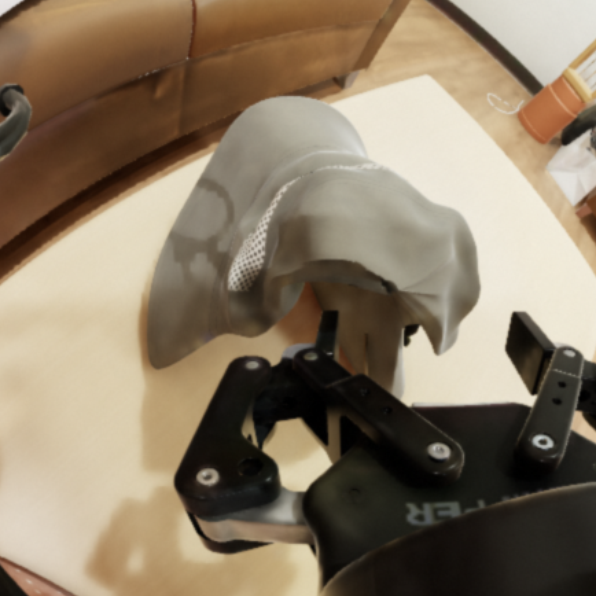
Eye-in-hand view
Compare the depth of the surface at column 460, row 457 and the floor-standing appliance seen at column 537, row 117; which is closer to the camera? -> The surface at column 460, row 457.
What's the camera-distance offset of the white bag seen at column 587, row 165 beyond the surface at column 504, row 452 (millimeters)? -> 1145 mm.
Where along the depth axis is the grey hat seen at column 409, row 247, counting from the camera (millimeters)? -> 135 mm.
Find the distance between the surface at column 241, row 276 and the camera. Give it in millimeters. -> 164 mm.
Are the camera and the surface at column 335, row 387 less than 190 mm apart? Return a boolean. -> True
